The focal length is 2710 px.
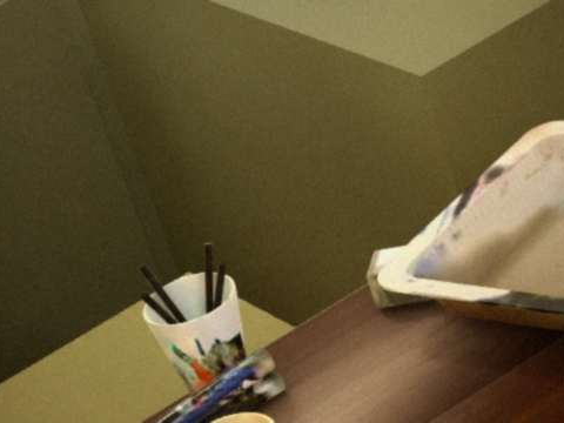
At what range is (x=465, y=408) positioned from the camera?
99.08 inches

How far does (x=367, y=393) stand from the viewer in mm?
2592

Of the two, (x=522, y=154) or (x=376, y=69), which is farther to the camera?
(x=376, y=69)

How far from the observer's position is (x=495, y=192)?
2.750m

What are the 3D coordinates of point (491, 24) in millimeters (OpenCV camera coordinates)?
(284, -253, 3666)

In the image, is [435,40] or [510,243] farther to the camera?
[435,40]

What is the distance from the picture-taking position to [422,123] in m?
3.657

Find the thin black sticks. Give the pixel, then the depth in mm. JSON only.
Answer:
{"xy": [148, 302], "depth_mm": 2596}

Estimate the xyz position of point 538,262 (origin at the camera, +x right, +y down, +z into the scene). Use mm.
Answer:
(256, 51, 2702)

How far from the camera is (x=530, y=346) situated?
2.579m

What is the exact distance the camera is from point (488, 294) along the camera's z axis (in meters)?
2.561

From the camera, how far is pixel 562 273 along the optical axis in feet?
8.761

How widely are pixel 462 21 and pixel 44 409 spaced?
0.950 m

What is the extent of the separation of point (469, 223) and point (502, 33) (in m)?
0.966

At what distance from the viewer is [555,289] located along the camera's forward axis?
264.7cm

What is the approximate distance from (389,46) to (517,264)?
103.5cm

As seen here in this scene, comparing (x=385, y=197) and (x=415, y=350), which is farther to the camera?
(x=385, y=197)

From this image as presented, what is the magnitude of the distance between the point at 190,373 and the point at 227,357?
3.9 cm
